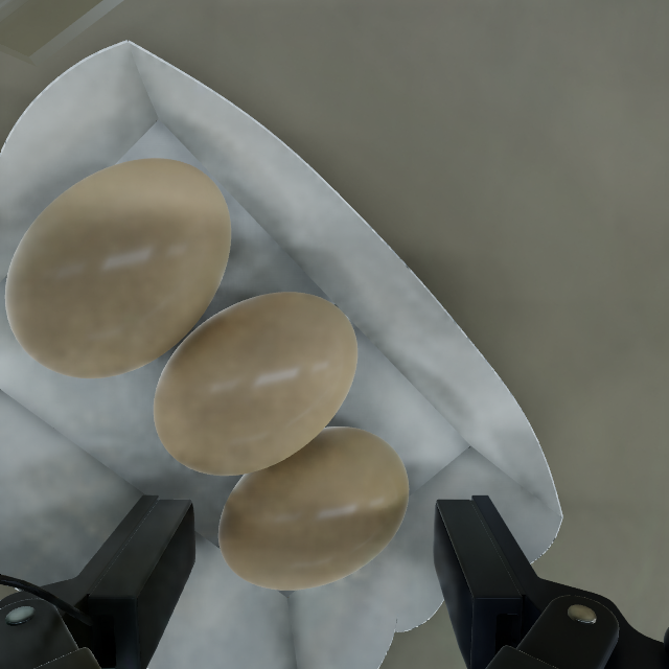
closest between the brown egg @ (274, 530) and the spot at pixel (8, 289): the spot at pixel (8, 289)
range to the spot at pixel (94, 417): 16.9 centimeters
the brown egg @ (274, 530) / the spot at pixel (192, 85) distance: 10.8 centimeters
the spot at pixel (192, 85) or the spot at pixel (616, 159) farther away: the spot at pixel (616, 159)
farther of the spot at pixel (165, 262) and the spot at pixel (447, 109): the spot at pixel (447, 109)
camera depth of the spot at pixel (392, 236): 16.3 centimeters
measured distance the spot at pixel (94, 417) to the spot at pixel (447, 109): 13.7 centimeters
